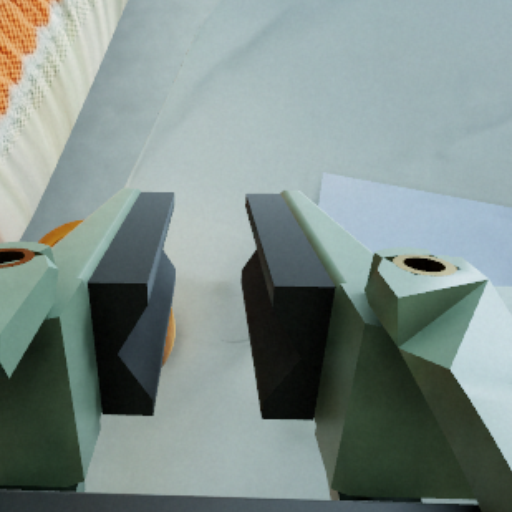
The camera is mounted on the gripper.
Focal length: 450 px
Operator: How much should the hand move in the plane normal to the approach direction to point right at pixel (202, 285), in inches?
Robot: left 0.1 in and down 5.4 in
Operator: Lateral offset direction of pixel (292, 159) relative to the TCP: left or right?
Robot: right
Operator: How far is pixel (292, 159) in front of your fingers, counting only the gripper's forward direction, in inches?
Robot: roughly 14.5 in
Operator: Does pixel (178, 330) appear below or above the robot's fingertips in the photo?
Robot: below
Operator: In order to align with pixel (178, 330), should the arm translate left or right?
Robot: left
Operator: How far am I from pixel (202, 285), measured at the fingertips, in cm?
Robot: roughly 31.0 cm
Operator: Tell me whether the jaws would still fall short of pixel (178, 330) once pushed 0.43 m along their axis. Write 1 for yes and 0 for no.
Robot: 0
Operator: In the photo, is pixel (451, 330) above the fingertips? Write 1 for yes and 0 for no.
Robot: 0
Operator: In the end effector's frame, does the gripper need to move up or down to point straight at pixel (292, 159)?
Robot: down
